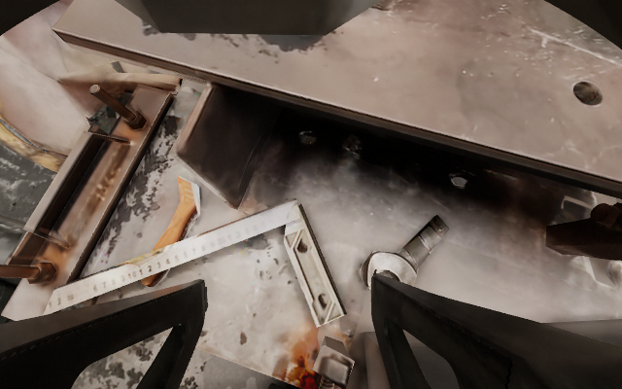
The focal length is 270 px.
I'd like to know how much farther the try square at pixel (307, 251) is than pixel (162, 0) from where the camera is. approximately 0.285 m
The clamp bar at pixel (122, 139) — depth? approximately 0.355 m
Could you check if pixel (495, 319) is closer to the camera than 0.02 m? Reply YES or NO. NO
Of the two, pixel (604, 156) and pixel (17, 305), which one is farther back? pixel (17, 305)
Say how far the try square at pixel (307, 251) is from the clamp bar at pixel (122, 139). approximately 0.283 m
